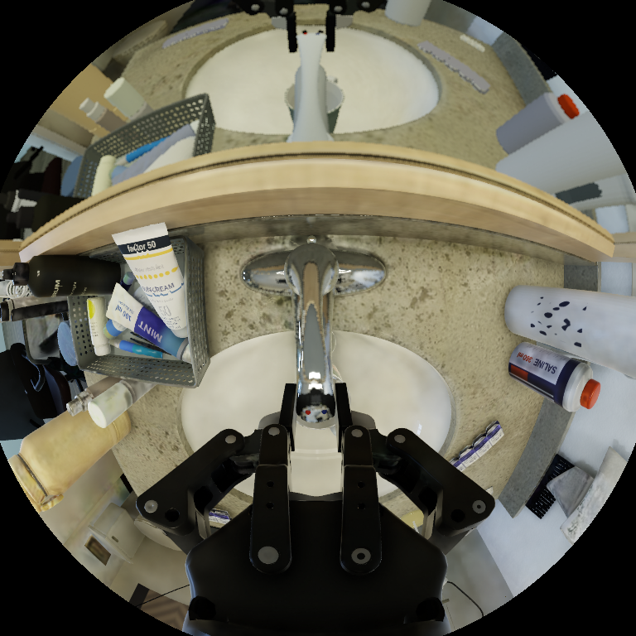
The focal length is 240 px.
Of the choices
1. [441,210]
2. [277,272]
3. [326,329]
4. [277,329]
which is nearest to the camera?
[441,210]

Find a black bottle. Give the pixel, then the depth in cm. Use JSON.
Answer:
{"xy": [83, 273], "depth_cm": 17.4}

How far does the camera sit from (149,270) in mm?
165

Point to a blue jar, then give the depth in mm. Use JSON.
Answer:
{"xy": [67, 339], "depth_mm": 207}

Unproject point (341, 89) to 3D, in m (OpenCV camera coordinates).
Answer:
(0.008, -0.076, 0.051)

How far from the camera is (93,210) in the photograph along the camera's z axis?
4.00 inches

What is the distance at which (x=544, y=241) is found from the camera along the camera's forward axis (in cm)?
15.3

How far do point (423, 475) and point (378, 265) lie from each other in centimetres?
20.6

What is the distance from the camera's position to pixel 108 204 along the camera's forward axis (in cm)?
10.2

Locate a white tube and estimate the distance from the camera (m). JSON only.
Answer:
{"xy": [161, 281], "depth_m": 0.175}

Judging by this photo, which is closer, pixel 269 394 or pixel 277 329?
pixel 277 329

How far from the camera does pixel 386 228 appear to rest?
20.7 cm

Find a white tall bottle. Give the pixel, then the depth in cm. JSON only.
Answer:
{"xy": [570, 315], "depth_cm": 14.1}

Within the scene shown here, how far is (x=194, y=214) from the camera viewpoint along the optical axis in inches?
5.49

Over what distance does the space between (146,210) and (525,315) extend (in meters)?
0.387

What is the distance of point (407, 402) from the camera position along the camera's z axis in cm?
39.8

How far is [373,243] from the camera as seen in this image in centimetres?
24.6

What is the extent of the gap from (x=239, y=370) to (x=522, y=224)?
0.444 m

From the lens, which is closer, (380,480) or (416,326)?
(416,326)

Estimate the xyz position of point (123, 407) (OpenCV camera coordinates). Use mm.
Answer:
(-220, 102, 189)

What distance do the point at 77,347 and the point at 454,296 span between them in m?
0.521
